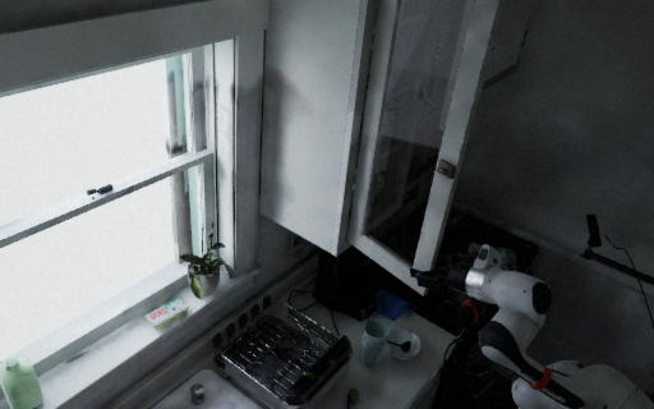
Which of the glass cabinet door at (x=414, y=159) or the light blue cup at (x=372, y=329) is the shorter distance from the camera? glass cabinet door
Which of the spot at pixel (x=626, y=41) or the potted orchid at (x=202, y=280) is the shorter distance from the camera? potted orchid at (x=202, y=280)
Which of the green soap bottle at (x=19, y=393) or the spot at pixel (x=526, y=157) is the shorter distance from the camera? green soap bottle at (x=19, y=393)
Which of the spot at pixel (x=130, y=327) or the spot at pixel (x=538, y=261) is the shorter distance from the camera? spot at pixel (x=130, y=327)
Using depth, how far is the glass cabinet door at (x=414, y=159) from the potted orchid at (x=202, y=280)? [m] 0.8
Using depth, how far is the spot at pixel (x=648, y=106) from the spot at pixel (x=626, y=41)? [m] 0.3
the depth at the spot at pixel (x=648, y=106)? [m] 2.1
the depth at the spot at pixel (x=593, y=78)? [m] 2.1
